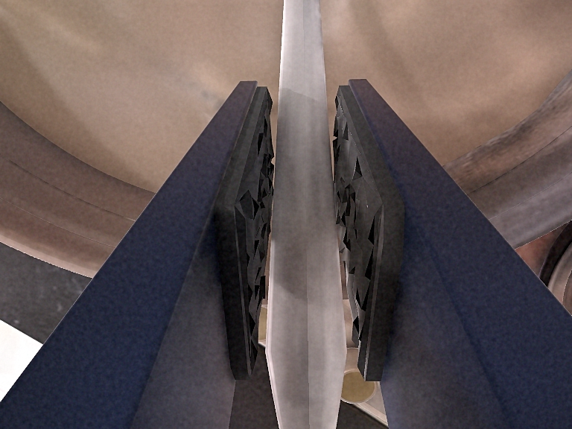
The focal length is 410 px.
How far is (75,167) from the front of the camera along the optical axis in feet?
0.443

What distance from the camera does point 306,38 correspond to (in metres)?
0.093

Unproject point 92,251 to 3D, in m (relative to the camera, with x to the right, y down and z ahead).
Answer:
(-0.051, 0.010, 0.109)

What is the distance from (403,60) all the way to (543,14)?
4.0 centimetres

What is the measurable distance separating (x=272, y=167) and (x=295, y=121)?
0.011 m

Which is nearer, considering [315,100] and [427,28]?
[315,100]

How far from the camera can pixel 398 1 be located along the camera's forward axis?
4.47 inches

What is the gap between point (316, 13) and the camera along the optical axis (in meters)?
0.095

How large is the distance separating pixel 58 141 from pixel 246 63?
0.069m

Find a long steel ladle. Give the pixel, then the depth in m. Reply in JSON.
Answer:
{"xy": [309, 347], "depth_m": 0.073}

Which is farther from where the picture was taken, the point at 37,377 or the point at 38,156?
the point at 38,156

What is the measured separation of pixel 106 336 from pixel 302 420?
5.4 cm

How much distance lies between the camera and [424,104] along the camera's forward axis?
0.123 m

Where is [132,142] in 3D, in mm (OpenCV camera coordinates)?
(-51, -24, 137)

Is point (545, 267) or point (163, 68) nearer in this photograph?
point (163, 68)

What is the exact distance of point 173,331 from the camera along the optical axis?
2.7 centimetres

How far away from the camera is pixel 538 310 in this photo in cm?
2.6

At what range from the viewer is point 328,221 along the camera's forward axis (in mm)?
81
